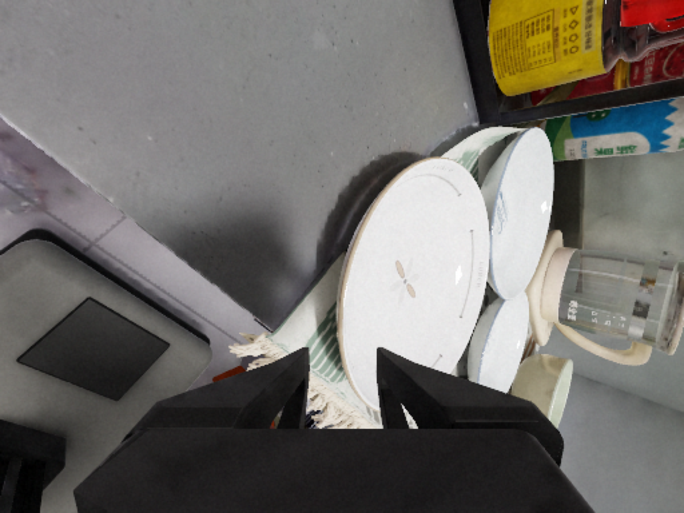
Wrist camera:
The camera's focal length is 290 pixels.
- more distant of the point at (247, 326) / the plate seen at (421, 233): the point at (247, 326)
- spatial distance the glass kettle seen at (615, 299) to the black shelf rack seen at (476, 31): 0.438 m
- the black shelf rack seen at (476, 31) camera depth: 0.240 m
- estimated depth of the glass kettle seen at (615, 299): 0.431 m
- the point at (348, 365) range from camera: 0.165 m
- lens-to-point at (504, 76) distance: 0.255 m
